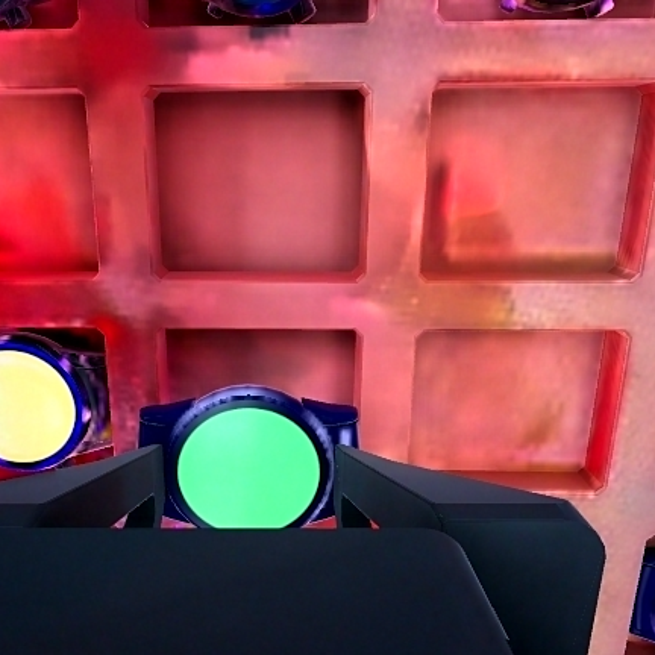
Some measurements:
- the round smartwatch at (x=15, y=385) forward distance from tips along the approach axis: 0.024 metres
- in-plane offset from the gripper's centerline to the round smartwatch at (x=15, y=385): left: 0.066 metres, up: 0.013 metres
